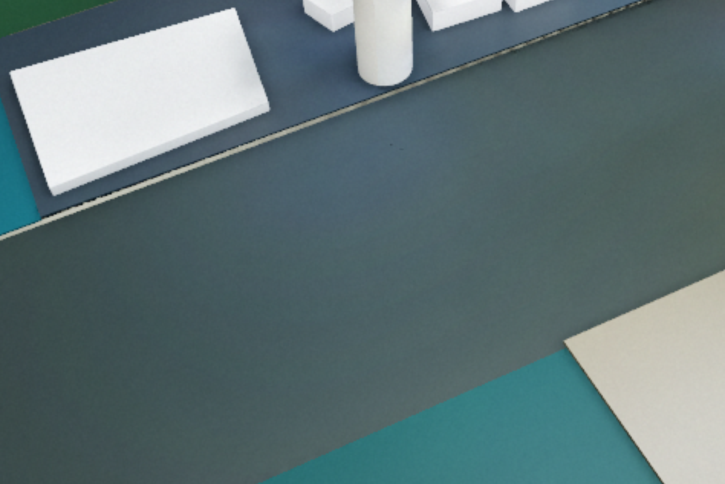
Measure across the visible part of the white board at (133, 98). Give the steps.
Actual size ≈ 24.4 cm
Edges: (30, 134), (252, 58)
Size in the image = √((252 − 30)² + (134 − 58)²) = 235 px
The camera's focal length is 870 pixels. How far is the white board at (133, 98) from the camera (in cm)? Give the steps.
Depth = focal length × actual size ÷ size in the image = 870 × 24.4 ÷ 235 = 90.3 cm
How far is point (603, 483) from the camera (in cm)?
66.6
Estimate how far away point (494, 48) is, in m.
0.943
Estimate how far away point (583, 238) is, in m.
0.808
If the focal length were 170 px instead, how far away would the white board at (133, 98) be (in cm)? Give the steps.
Depth = focal length × actual size ÷ size in the image = 170 × 24.4 ÷ 235 = 17.7 cm
